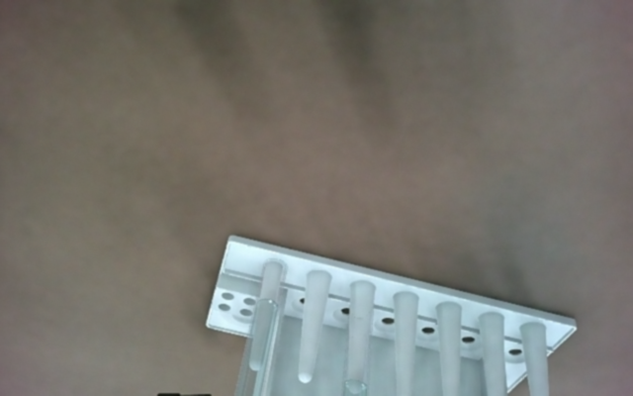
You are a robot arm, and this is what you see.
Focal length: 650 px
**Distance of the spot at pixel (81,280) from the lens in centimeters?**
about 43.7 cm

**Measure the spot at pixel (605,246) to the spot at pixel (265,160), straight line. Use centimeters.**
about 19.1 cm

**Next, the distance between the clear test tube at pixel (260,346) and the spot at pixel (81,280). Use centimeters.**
about 15.9 cm

